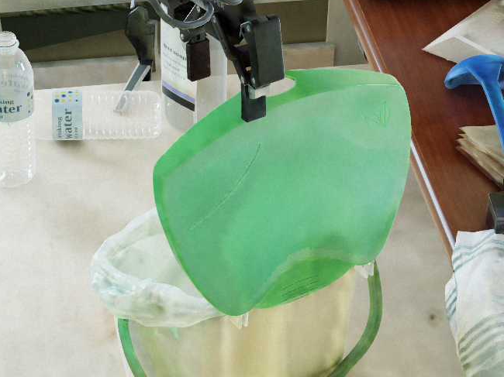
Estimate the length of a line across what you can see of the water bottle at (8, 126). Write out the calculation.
Physical span ≈ 19.3 cm
Edge pixels: (5, 31), (11, 187)
Apparent span = √((11 − 5)² + (187 − 31)²) = 156 px
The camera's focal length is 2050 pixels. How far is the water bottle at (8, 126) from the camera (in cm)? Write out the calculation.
Depth = focal length × physical span / apparent span = 2050 × 19.3 / 156 = 253.6 cm
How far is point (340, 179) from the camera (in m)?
1.926
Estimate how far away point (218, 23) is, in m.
1.758
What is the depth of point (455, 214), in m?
2.179
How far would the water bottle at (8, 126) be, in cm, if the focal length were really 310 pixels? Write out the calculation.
Depth = focal length × physical span / apparent span = 310 × 19.3 / 156 = 38.4 cm
